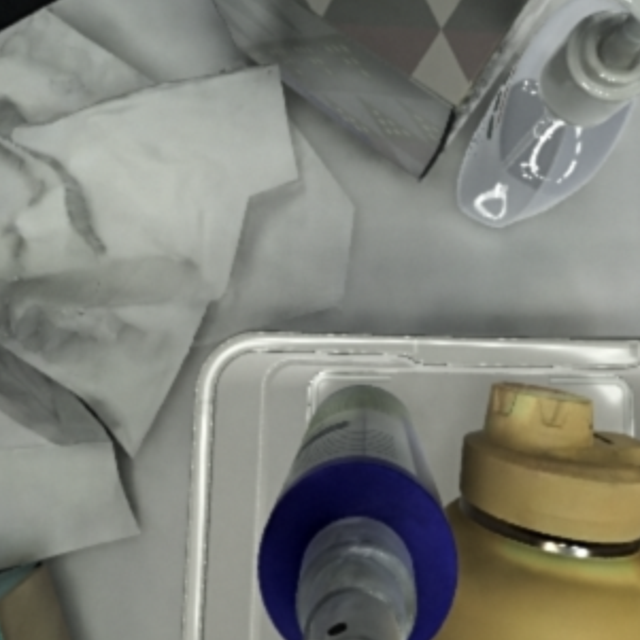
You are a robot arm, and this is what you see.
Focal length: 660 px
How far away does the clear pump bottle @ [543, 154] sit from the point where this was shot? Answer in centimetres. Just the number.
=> 20.2
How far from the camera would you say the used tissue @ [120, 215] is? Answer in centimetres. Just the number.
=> 30.2
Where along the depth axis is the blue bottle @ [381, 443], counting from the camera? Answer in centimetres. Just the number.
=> 20.0
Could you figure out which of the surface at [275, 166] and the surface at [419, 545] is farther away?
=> surface at [275, 166]
